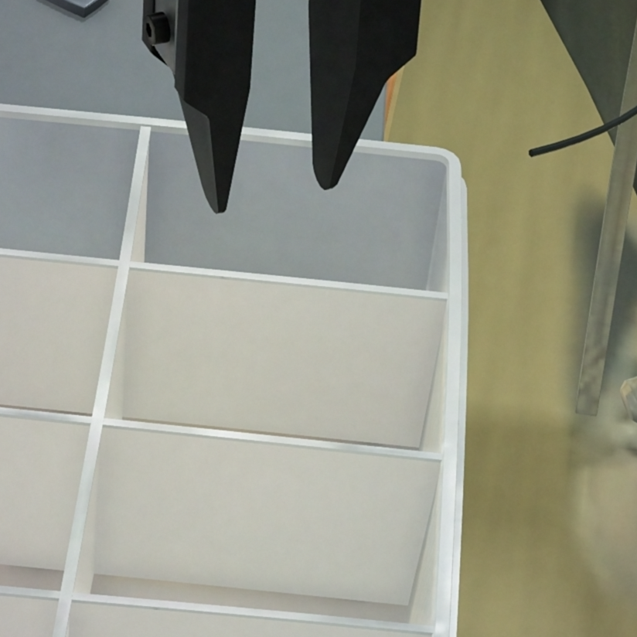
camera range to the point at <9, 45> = 674 mm
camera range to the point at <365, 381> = 569 mm
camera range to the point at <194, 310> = 558 mm
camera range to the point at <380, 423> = 576 mm
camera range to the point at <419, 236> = 599 mm
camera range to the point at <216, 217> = 599 mm
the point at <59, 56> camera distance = 672 mm
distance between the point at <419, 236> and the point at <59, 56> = 119 mm
